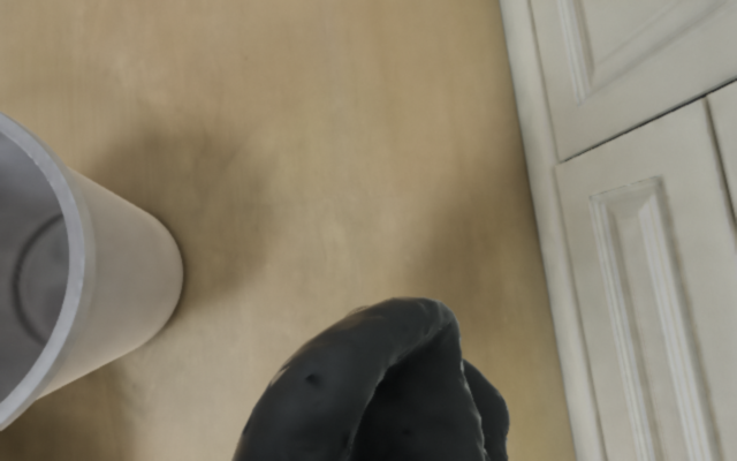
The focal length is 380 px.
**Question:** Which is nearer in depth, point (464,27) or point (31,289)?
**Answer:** Point (31,289)

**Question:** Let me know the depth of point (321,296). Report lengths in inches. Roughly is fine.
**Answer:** 19 inches

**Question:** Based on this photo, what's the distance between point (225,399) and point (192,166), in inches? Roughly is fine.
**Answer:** 11 inches

